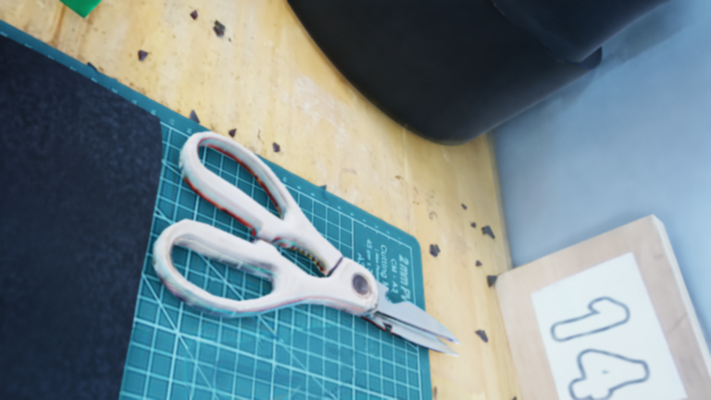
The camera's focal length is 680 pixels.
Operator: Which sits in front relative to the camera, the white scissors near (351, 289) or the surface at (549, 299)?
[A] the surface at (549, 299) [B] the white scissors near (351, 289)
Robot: B
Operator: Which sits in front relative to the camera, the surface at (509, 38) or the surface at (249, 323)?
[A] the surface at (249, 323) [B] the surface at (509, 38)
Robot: A
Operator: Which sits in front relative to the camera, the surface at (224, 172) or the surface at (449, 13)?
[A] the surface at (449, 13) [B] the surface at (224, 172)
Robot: B
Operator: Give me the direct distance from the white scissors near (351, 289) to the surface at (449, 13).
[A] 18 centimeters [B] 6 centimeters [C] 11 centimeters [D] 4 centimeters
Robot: A
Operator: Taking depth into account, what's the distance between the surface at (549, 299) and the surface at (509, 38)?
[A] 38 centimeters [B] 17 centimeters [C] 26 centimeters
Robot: B
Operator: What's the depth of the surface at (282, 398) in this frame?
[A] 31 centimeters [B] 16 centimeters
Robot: A
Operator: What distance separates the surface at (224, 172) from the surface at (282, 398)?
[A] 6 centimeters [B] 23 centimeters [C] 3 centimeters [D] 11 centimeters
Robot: D
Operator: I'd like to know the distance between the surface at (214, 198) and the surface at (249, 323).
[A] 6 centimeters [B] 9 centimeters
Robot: A
